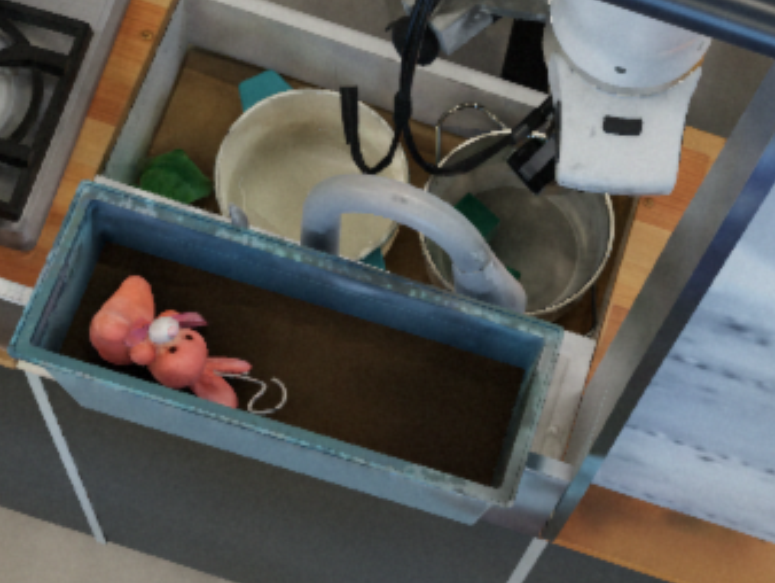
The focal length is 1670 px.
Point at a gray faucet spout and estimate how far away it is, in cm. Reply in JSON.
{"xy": [326, 216], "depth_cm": 83.7}
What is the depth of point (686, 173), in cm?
107.9
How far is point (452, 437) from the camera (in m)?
0.867
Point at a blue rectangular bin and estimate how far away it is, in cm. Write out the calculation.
Pixel: (370, 363)
Opposite edges: (39, 278), (536, 431)
Span in pixels = sqrt((536 - 39)**2 + (431 - 278)**2) = 520 px
True span ~ 25.8 cm
Depth = focal length * true span / span in pixels = 1670 * 25.8 / 520 = 82.9 cm
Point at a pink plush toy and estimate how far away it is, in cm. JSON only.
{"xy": [124, 340], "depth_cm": 82.9}
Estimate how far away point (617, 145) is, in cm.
87.5
